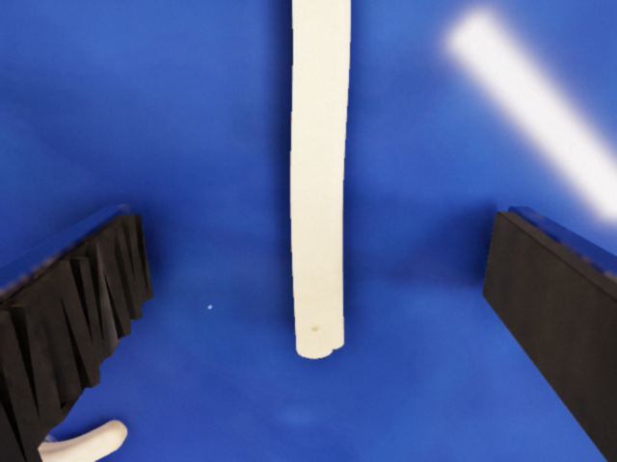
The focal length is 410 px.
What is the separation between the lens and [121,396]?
0.335 ft

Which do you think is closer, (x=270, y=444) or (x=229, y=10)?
(x=229, y=10)

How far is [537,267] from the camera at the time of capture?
6.6 centimetres

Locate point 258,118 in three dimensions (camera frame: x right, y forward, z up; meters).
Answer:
(-0.010, 0.085, 0.023)

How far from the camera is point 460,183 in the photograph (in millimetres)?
88

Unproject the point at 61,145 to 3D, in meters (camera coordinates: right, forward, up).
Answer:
(-0.052, 0.087, 0.018)

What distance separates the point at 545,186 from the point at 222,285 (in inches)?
2.90

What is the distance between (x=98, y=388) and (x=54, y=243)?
0.178ft

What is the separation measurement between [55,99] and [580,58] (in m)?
0.106

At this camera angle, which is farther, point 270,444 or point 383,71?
point 270,444

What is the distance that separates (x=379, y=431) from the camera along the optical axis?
4.09 inches

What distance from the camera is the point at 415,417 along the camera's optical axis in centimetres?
10.3

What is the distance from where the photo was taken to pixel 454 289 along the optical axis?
0.094 m

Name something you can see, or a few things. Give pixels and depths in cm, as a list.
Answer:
- beige curved bar [317, 27]: 7.1 cm

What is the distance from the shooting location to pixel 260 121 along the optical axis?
3.36 inches

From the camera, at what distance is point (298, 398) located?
102 millimetres

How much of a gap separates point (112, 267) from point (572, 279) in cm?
7.1

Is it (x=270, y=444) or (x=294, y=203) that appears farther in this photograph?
(x=270, y=444)
